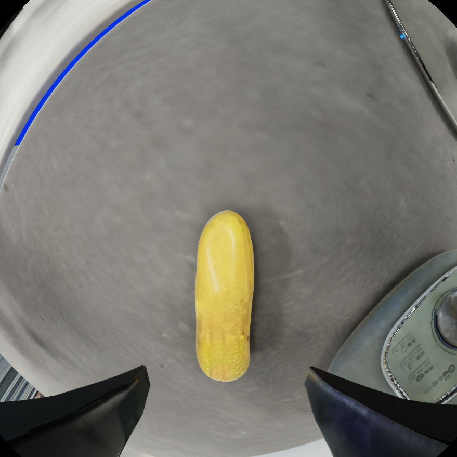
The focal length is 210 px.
The side-to-side move that centers the gripper on the yellow corn at 215,338 is 0.8 cm left.
Aligning the claw with the surface at 119,119 in the end effector's frame takes 7.0 cm left and 12.3 cm up.
Reaching the surface at 98,208 means the fingers travel 9.2 cm left, 6.6 cm up and 6.9 cm forward.
The forward offset of the yellow corn at 215,338 from the gripper's fingertips along the approach axis is 5.0 cm.
